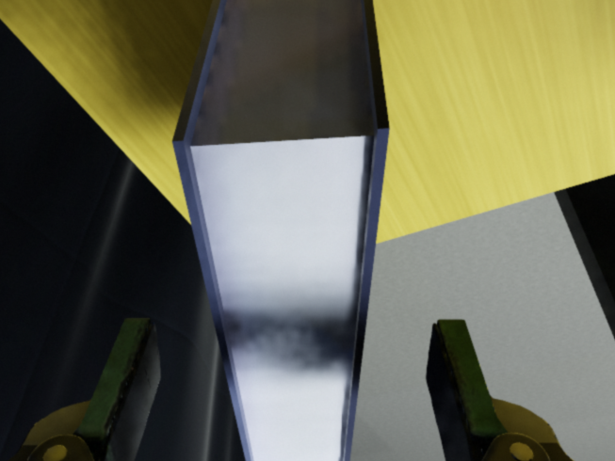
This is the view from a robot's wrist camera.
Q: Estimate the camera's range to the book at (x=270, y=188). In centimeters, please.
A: 10.2
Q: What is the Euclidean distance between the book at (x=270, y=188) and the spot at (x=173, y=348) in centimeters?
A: 113.0
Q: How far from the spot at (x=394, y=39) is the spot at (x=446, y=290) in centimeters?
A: 154.3
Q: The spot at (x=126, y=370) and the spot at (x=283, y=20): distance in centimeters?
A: 9.0
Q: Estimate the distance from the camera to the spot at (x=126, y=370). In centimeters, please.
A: 13.2
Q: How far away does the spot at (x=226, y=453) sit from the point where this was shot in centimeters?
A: 134.5
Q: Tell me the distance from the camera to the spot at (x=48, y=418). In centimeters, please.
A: 12.4
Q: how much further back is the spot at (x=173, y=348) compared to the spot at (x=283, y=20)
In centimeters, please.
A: 104.5
